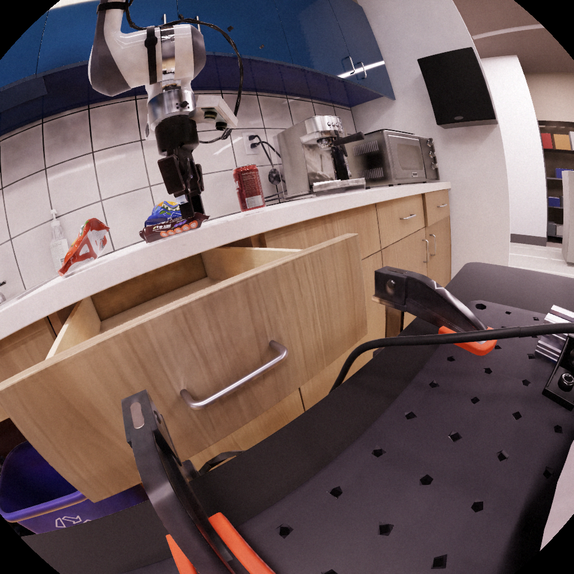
The red chip bag at [94, 245] sits 13 inches from the camera.
The 3D distance between the spot at pixel [427, 132] and the red chip bag at [94, 245] comes to 66 inches.
distance from the red soda can at [255, 195] to the drawer at [440, 204] is roughly 43 inches
In camera coordinates, the spot at pixel [109, 159] has a depth of 28 inches.
Measured from the camera, the farther of the red soda can at [255, 195] and the spot at pixel [453, 414] is the red soda can at [255, 195].
The drawer at [440, 204] is at a depth of 44 inches.
Measured from the camera, the spot at pixel [301, 127] is 31 inches away.
